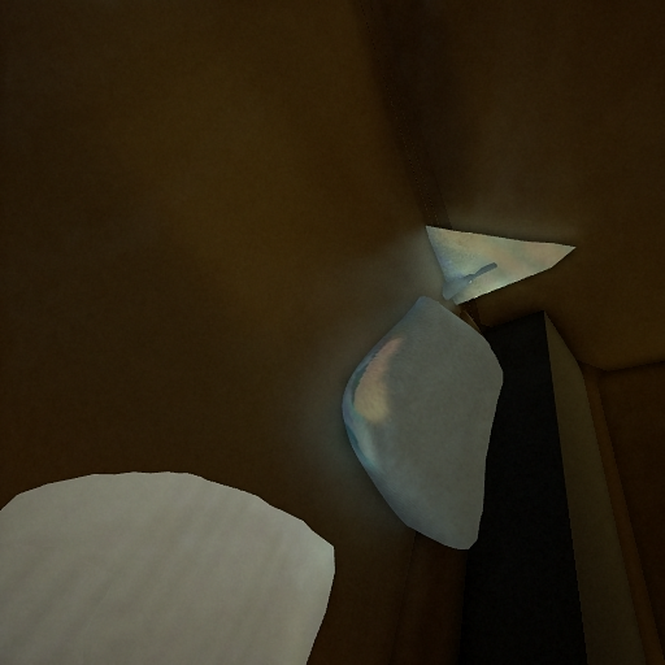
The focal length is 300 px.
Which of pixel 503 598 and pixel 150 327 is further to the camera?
pixel 503 598

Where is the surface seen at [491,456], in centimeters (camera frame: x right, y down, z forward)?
(12.2, 9.5, 22.8)

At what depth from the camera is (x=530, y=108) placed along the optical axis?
0.700 ft

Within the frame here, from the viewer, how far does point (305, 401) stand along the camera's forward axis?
0.454ft

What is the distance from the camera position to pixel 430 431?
14.6 centimetres

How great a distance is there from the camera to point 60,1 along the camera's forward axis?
3.26 inches

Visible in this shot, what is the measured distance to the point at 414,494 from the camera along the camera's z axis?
0.445 ft

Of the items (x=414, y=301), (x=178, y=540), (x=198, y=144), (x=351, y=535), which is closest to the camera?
(x=178, y=540)

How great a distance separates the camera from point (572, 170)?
8.92 inches

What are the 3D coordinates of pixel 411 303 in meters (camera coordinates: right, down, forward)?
(0.062, -0.023, 0.237)

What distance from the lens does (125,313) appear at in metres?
0.088

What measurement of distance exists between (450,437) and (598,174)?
0.231 meters

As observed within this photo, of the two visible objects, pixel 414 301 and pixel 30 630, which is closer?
pixel 30 630

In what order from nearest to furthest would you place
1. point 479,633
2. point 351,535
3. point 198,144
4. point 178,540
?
point 178,540, point 198,144, point 351,535, point 479,633

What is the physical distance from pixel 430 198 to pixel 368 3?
0.141 m

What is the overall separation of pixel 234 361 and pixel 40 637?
0.257 ft

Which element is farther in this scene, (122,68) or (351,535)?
(351,535)

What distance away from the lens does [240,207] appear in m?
0.126

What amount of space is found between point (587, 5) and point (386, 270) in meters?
0.190

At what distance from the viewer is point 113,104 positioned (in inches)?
3.61

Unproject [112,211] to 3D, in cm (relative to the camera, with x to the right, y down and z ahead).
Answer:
(-6.5, -3.6, 8.9)

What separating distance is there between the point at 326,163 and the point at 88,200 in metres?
0.130

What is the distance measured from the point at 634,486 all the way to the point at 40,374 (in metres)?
0.369
